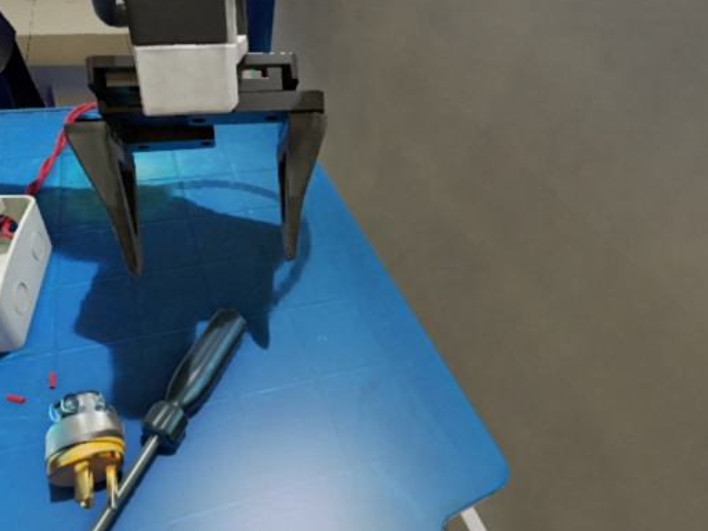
<question>Which of the point at (434, 322) or the point at (185, 79) is the shorter distance from the camera? Use a full sentence.</question>
<answer>Looking at the point at (434, 322) and the point at (185, 79), the camera sits closer to the point at (185, 79).</answer>
<question>Looking at this photo, would you say the point at (303, 336) is nearer to the camera than the point at (458, 356)?</question>
<answer>yep</answer>
<question>Okay, the point at (585, 22) versus the screwdriver located at (217, 353): which one's closer to the camera? Use a full sentence.</question>
<answer>Between the point at (585, 22) and the screwdriver located at (217, 353), the one more in the foreground is the screwdriver located at (217, 353).</answer>
